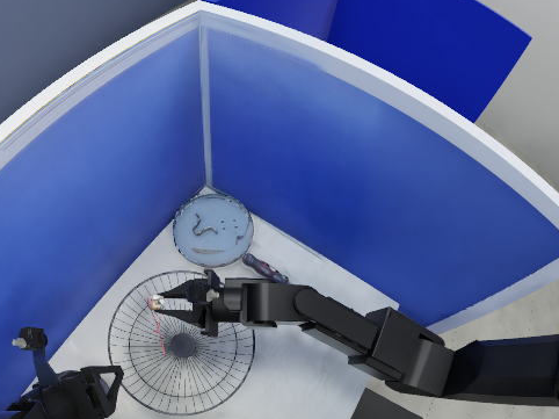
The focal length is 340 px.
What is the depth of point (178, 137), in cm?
62.2
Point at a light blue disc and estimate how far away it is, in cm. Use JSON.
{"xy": [224, 217], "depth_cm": 83.3}
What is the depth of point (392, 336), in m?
0.493
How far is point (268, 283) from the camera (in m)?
0.505
